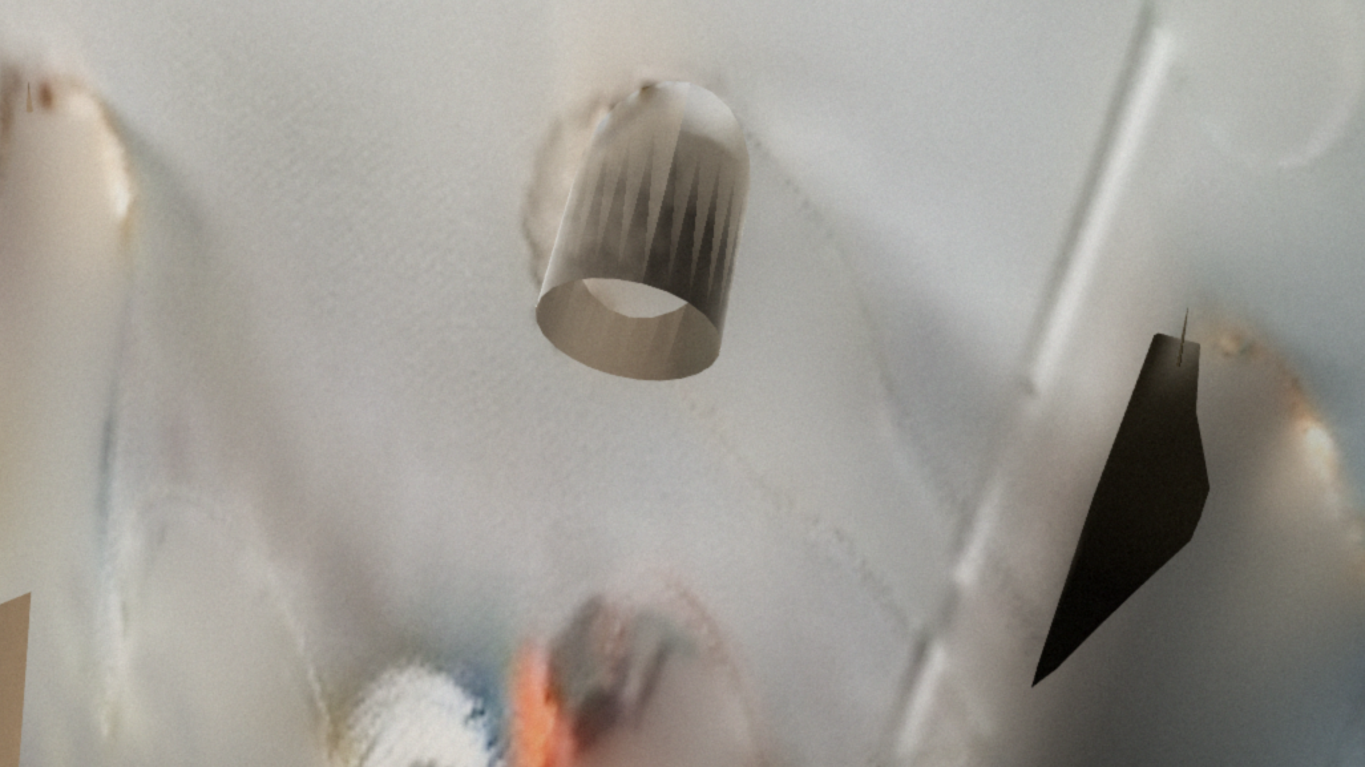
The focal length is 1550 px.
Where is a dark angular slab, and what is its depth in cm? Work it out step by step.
Pixel: (1155, 524)
Opposite edges: (1095, 492), (1194, 529)
Size in pixels = sqrt((1194 - 1095)^2 + (529 - 492)^2) = 106 px
Physical size: about 3.0 cm
Depth = focal length * physical size / size in pixels = 1550 * 3.0 / 106 = 43.9 cm
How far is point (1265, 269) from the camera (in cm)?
40.0
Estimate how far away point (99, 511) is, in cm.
43.6
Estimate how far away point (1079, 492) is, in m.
0.424
